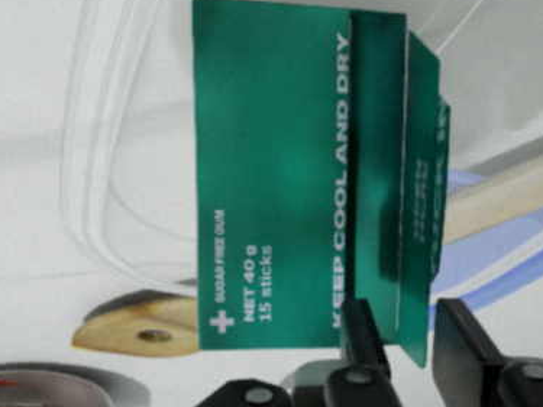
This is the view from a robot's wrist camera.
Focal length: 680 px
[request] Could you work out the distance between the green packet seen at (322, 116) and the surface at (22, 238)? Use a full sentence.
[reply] The green packet seen at (322, 116) and the surface at (22, 238) sit about 6.9 in from each other.
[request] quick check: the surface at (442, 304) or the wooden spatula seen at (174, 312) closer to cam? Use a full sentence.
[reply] From the camera's viewpoint, the closer of the surface at (442, 304) and the wooden spatula seen at (174, 312) is the surface at (442, 304).
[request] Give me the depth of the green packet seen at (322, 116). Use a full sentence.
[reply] From the look of it, the green packet seen at (322, 116) is 7.0 in from the camera.
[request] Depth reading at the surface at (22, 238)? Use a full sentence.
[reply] The surface at (22, 238) has a depth from the camera of 11.8 in.
